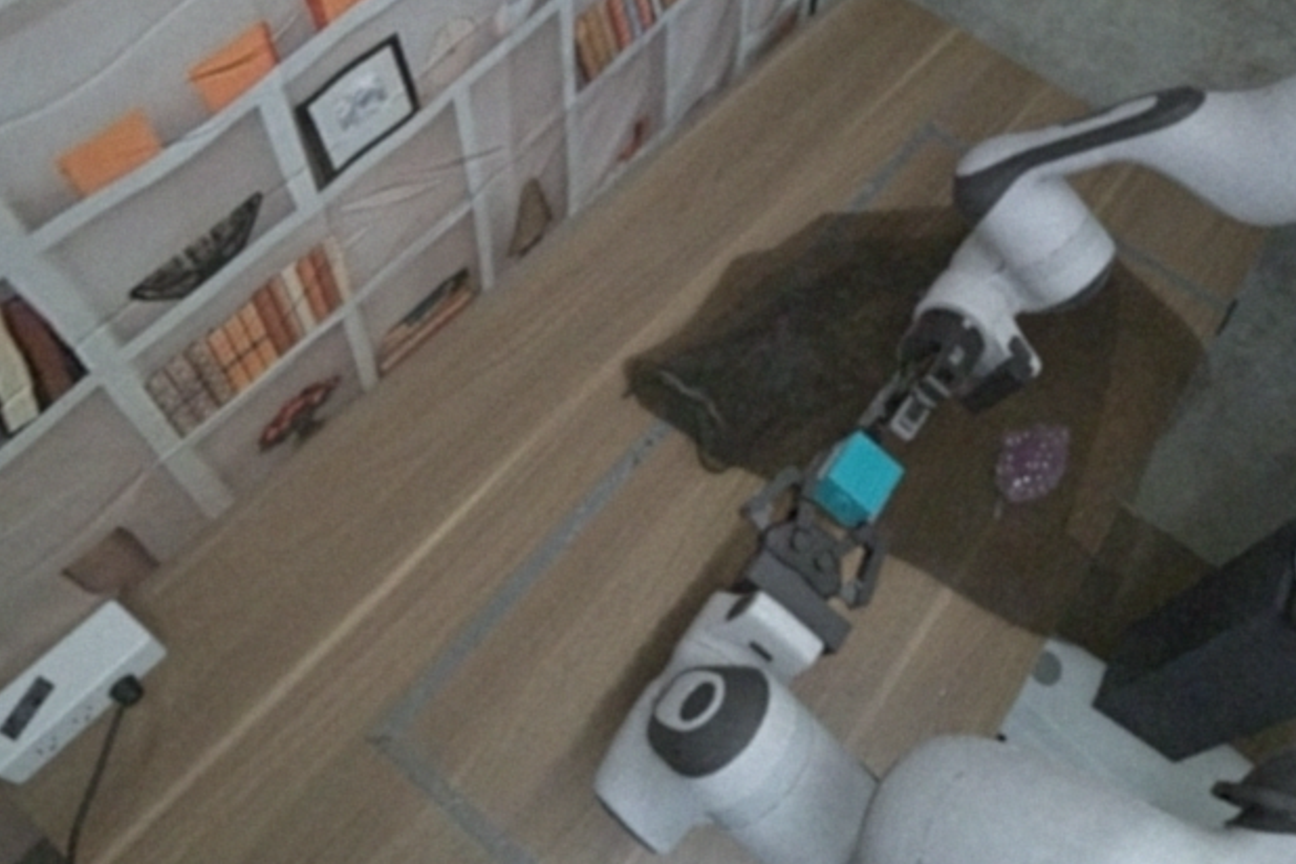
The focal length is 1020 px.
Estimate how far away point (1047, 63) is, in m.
1.570
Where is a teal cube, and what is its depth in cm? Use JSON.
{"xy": [854, 470], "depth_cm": 89.8}
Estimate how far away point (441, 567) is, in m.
1.022
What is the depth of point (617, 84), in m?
1.195
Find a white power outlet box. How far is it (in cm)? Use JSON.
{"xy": [124, 653], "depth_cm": 88.9}
